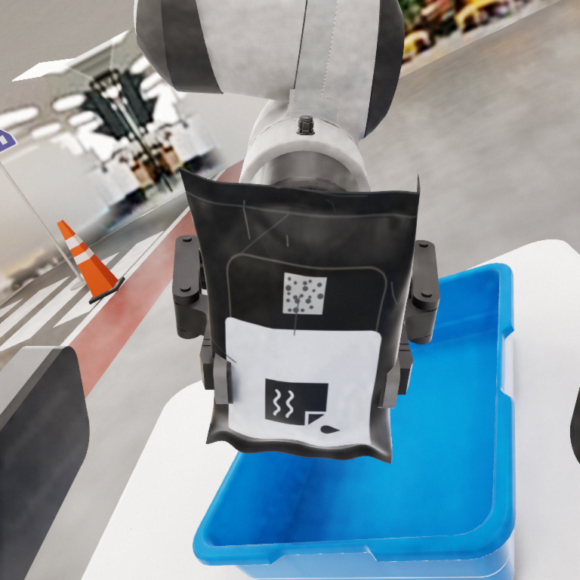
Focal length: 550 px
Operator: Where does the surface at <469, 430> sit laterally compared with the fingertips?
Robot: Roughly 14.7 cm right.
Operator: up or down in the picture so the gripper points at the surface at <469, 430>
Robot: It's down.
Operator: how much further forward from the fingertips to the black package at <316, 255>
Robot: Approx. 8.2 cm.
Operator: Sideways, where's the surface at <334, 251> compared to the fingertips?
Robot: About 0.7 cm right, I think.
